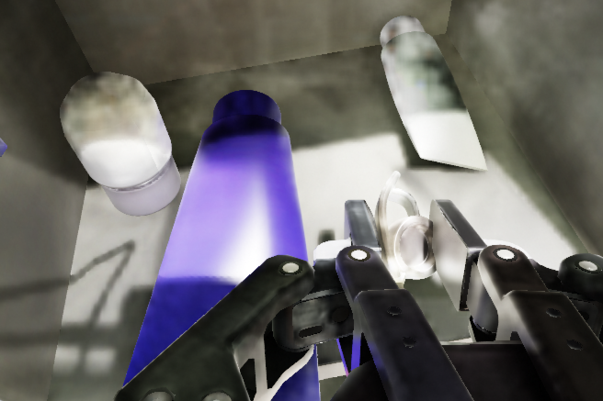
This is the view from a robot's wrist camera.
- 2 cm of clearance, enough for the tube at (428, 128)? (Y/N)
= N.
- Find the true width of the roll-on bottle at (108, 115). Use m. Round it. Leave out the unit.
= 0.04
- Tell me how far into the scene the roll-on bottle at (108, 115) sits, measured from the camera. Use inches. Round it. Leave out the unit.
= 7
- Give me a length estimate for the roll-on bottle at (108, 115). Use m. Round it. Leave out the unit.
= 0.07
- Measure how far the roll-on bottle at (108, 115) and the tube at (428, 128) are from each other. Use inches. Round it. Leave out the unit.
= 6
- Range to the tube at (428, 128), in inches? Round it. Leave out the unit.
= 9
